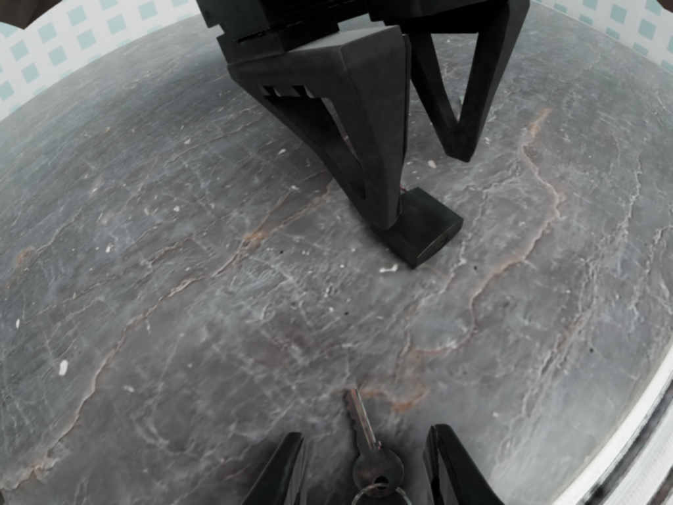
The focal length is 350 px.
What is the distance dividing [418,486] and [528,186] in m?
0.160

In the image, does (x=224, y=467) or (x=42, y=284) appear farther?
(x=42, y=284)

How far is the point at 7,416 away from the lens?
0.363ft

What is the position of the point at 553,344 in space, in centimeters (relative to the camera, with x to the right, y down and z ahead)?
(8.9, 3.8, 12.1)

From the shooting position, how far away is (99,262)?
0.542 ft

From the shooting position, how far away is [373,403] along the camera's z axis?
11.7 cm

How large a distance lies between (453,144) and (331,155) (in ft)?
0.214

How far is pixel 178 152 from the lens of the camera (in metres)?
0.216

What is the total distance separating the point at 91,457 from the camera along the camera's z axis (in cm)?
10.4

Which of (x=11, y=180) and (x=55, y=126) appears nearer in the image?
(x=11, y=180)

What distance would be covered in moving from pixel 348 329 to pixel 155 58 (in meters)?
0.422

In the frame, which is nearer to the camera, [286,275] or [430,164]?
[286,275]

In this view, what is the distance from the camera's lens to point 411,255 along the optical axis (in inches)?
5.55

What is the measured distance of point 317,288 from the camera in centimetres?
14.6

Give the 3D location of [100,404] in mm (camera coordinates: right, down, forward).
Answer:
(-103, 67, 119)

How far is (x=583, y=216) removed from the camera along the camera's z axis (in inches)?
6.23

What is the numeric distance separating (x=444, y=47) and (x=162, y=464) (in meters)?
0.379
